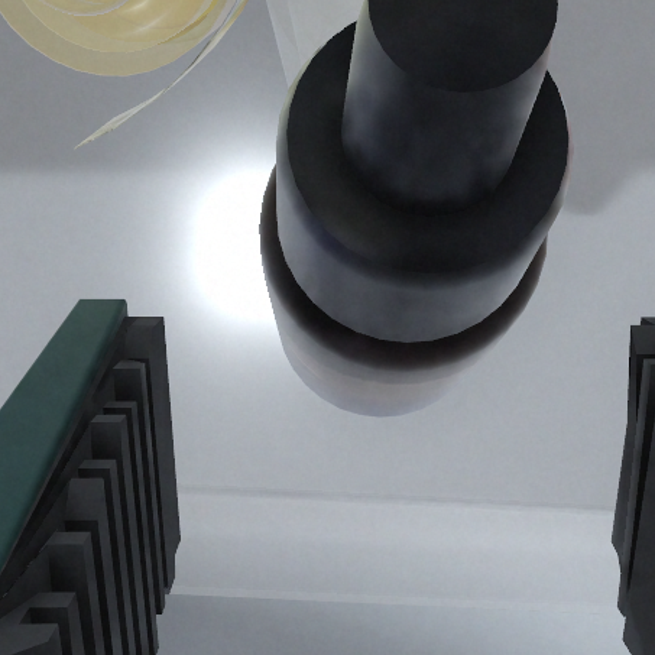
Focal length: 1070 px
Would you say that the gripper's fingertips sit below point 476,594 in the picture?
no
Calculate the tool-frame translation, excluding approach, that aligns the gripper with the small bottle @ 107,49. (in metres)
0.028 metres to the left; 0.028 metres up
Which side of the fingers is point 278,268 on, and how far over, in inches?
0.4 inches to the left
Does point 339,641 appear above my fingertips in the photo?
no
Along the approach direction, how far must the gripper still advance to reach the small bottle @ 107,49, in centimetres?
around 2.5 centimetres
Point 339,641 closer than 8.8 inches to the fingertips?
yes
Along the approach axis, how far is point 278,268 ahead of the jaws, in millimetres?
around 11 millimetres
